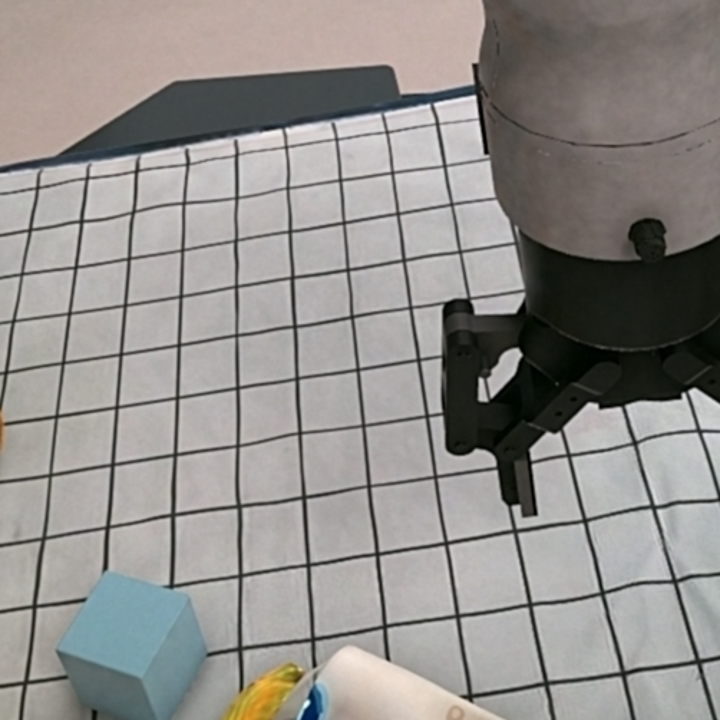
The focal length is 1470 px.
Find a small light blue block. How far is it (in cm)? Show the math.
Location: (121, 644)
Opposite edges: (97, 711), (167, 588)
Span in pixels = sqrt((167 - 97)^2 + (711 - 588)^2) = 142 px
Real span ≈ 7.3 cm
Depth = focal length * real span / span in pixels = 1470 * 7.3 / 142 = 75.6 cm
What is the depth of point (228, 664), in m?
0.760
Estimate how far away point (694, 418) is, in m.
0.840
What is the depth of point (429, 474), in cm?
84.1
